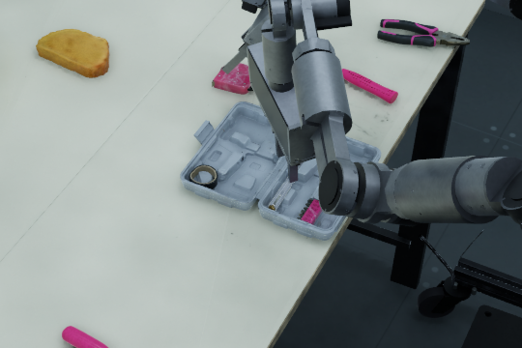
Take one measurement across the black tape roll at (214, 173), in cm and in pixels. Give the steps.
True span: about 4.2 cm
Opposite edges: (191, 171), (217, 179)
Span in pixels = sqrt((217 - 191)^2 + (179 - 171)^2) = 27 px
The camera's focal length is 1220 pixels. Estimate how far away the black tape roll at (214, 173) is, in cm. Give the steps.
Depth = focal length * true span / span in pixels = 1220 * 4.2 / 27 = 189.8 cm
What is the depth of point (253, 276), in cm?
169.5
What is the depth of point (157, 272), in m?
1.69
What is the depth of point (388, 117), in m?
1.94
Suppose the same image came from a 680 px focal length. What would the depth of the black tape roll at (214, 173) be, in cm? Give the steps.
Depth = focal length * true span / span in pixels = 680 * 4.2 / 27 = 105.8 cm
